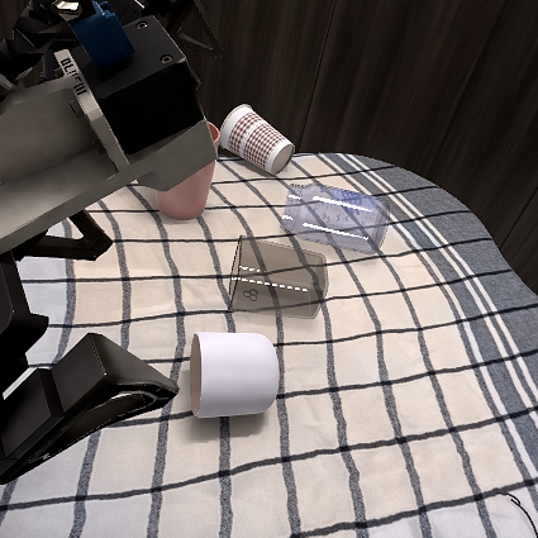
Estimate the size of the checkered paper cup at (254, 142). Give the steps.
Actual size ≈ 11.3 cm
Endpoints: (225, 117), (284, 169)
Apparent size = √((284 - 225)² + (169 - 117)²) = 79 px
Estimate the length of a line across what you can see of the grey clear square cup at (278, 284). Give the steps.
Actual size ≈ 7.1 cm
Endpoints: (274, 315), (284, 245)
Apparent size = √((284 - 274)² + (315 - 245)²) = 71 px
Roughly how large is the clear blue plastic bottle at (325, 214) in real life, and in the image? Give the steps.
Actual size ≈ 12.1 cm
Endpoints: (284, 205), (387, 228)
Apparent size = √((387 - 284)² + (228 - 205)²) = 106 px
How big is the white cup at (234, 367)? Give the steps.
Actual size ≈ 6.4 cm
Endpoints: (234, 333), (234, 414)
Apparent size = 414 - 333 = 81 px
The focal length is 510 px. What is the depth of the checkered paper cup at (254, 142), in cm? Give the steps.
Depth = focal length × actual size / apparent size = 510 × 11.3 / 79 = 72.9 cm
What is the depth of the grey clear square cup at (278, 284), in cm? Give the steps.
Depth = focal length × actual size / apparent size = 510 × 7.1 / 71 = 51.0 cm
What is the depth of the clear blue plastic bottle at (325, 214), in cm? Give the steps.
Depth = focal length × actual size / apparent size = 510 × 12.1 / 106 = 58.2 cm
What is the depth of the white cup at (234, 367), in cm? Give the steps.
Depth = focal length × actual size / apparent size = 510 × 6.4 / 81 = 40.3 cm
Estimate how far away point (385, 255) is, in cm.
64.2
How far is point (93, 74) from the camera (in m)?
0.153
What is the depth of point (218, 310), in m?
0.511
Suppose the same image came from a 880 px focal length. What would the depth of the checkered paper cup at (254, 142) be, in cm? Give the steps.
Depth = focal length × actual size / apparent size = 880 × 11.3 / 79 = 125.9 cm
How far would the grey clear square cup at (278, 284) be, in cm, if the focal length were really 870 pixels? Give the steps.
Depth = focal length × actual size / apparent size = 870 × 7.1 / 71 = 87.0 cm
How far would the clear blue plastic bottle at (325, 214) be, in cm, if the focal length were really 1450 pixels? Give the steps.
Depth = focal length × actual size / apparent size = 1450 × 12.1 / 106 = 165.5 cm
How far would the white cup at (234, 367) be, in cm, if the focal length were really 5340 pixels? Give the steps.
Depth = focal length × actual size / apparent size = 5340 × 6.4 / 81 = 421.9 cm
